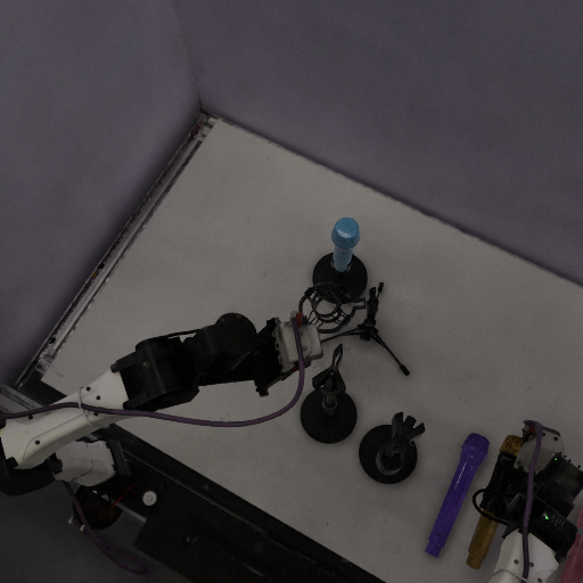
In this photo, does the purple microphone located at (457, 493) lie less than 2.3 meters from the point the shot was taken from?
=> yes
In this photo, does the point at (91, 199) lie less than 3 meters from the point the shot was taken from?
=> yes
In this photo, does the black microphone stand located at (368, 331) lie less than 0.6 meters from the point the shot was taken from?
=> no
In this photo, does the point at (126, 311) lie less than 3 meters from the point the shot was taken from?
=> yes
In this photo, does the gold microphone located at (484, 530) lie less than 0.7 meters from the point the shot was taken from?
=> no
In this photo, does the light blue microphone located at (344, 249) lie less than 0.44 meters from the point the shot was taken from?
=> no
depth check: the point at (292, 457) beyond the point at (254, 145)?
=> no
